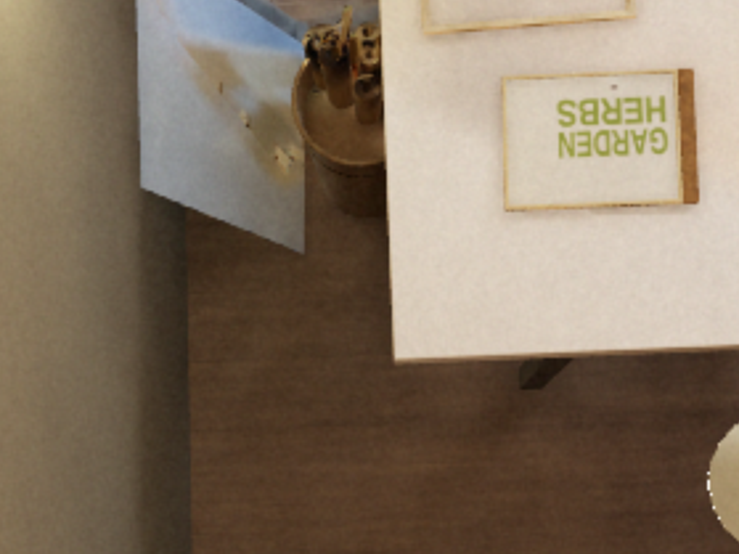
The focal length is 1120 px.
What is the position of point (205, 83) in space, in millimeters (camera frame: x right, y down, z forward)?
(-404, -471, 2811)

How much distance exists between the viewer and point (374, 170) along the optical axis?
2.64 meters

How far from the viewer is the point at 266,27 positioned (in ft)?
10.06

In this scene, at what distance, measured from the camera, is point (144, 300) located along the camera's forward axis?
2.52 metres

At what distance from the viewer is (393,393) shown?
299.2 cm

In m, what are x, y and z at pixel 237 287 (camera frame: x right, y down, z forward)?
(-0.361, 0.031, 3.067)

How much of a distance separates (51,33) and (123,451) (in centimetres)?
82.0

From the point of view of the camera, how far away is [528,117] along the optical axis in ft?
7.10

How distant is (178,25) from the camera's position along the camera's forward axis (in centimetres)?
275.4

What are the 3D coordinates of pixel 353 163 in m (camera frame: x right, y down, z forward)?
(-0.036, -0.254, 2.560)

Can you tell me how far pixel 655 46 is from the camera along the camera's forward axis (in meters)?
2.20

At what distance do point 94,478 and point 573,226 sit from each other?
1.00 m

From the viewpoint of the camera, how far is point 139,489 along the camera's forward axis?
235.6 centimetres

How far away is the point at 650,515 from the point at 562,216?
1.14 m

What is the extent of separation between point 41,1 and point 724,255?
1.29 meters

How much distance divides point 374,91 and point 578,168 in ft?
1.96

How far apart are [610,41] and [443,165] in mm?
406

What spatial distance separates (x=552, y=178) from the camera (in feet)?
7.01
